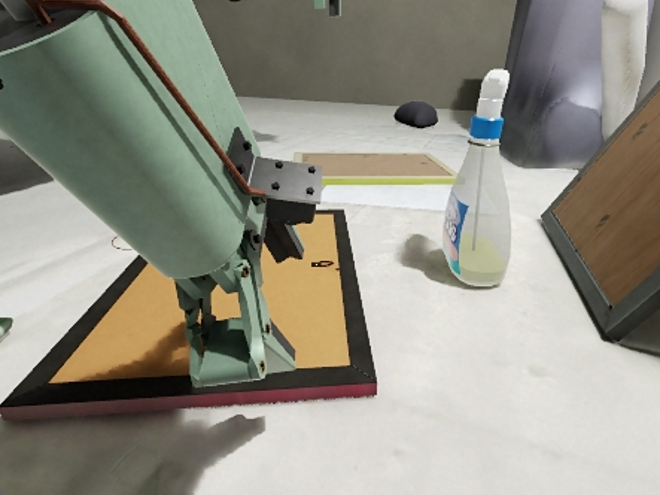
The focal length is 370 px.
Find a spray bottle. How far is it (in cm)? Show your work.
Location: (476, 193)
Opposite edges: (476, 138), (476, 286)
Apparent size = 286 - 138 = 148 px
Physical size ≈ 15.6 cm
Depth = focal length × physical size / apparent size = 370 × 15.6 / 148 = 39.0 cm
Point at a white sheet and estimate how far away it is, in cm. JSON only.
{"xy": [440, 193], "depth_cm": 70.4}
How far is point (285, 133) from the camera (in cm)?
123.8
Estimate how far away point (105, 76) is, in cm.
9.9
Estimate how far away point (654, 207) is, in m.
0.364
